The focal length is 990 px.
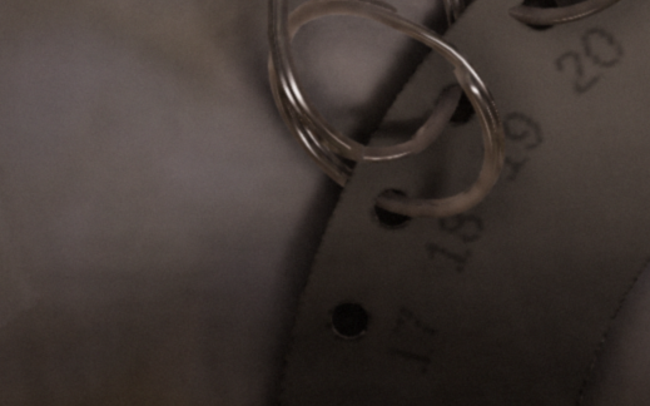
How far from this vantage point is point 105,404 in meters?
0.10

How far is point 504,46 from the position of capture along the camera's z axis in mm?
89

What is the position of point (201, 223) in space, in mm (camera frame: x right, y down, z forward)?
(-12, 2, 97)

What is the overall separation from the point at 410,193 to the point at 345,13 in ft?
0.07

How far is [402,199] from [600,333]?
0.02 metres

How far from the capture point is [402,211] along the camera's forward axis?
0.09m

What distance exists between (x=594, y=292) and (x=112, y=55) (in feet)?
0.17

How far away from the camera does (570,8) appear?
86mm

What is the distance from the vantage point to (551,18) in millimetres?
87

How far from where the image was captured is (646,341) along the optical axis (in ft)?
0.31

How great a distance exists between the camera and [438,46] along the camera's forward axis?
7.6 cm

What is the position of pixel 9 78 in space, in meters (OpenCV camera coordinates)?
(-0.031, -0.012, 0.097)

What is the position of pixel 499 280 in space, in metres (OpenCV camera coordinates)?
(0.016, 0.007, 0.092)

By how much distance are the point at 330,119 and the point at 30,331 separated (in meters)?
0.04

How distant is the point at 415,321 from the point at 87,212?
3.4cm

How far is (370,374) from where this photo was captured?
0.09 metres

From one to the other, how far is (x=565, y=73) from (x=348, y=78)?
20 mm

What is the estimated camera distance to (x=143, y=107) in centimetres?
9.7
